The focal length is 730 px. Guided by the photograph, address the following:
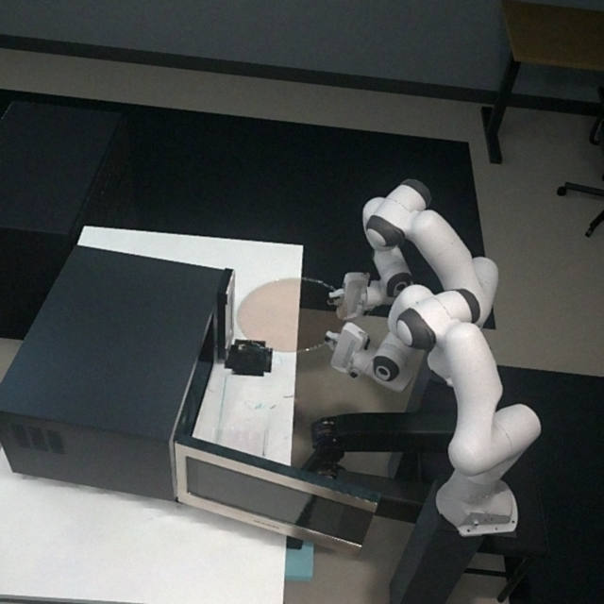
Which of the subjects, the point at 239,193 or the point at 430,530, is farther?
the point at 239,193

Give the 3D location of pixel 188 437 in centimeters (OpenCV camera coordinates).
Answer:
(-26.9, 32.0, 171.5)

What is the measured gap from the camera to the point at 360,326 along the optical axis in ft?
11.33

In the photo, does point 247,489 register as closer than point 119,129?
Yes

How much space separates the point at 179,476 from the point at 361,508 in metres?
0.47

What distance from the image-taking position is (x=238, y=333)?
2.37 meters

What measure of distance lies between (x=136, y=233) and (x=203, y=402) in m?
0.82

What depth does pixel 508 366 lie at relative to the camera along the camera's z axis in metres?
3.35

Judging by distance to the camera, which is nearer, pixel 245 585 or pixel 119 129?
pixel 245 585

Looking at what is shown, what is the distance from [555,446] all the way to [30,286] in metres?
2.28

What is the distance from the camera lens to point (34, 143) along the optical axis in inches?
120.67

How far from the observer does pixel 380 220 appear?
2.01 m

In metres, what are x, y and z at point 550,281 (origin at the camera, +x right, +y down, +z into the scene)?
(1.296, -0.106, 3.777)

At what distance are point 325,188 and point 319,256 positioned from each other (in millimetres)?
570

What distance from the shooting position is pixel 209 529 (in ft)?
6.24

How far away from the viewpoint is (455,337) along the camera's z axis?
1.70 m

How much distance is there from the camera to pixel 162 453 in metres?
1.75
